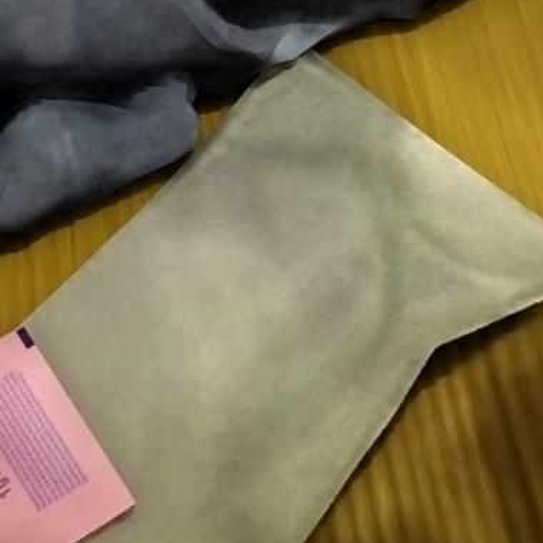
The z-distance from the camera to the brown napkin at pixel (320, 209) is 40 centimetres.
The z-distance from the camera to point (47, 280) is 40 centimetres.
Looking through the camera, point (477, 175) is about 40 centimetres away.
